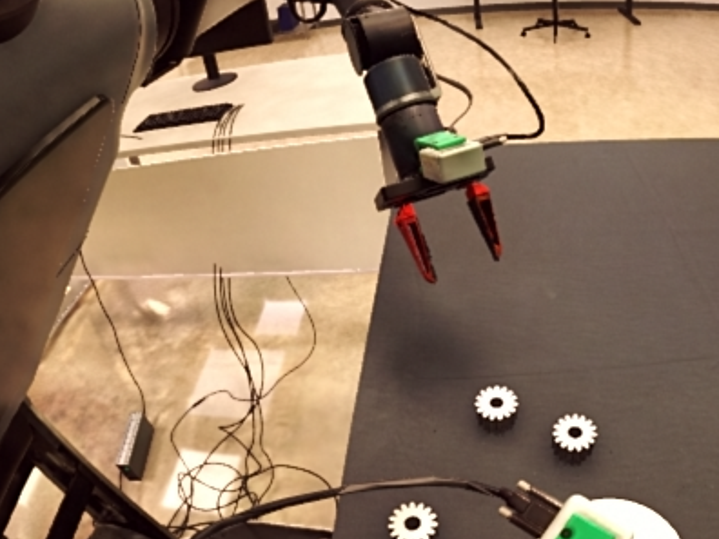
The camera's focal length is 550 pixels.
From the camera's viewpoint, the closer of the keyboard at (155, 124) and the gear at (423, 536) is the gear.
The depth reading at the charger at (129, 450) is 5.1 ft.
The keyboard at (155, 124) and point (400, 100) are 5.1 ft apart.
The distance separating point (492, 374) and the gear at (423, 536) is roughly 0.7 ft.
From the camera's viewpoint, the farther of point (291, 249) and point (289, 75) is point (289, 75).
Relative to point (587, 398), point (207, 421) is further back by 4.0 ft.
